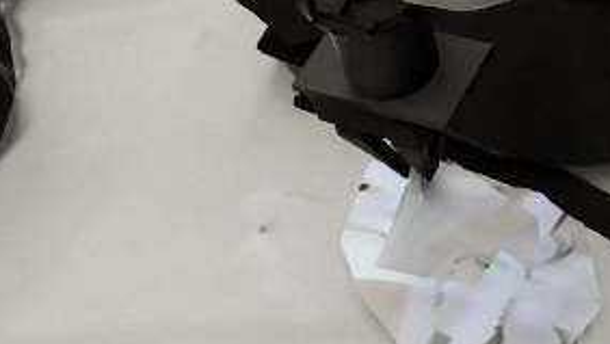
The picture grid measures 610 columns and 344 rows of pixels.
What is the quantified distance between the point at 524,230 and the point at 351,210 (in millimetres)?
145

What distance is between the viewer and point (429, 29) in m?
0.766

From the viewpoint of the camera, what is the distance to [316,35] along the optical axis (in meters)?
1.044

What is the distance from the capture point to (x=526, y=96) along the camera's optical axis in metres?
0.989

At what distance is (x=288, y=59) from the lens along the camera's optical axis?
1064 mm

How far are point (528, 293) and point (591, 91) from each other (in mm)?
182

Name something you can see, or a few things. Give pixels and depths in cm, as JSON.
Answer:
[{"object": "thin whitish sheet", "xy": [455, 217], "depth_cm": 86.2}]

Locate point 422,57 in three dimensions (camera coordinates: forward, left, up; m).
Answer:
(0.767, -0.067, 0.065)

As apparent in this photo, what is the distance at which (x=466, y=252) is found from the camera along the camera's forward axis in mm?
852

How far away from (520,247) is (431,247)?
0.218 ft

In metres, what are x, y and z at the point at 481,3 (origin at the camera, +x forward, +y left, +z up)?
(0.608, -0.079, 0.075)

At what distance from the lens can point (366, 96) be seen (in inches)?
30.87

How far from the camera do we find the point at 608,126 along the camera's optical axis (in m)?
0.958

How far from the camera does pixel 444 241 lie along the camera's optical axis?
85.5cm
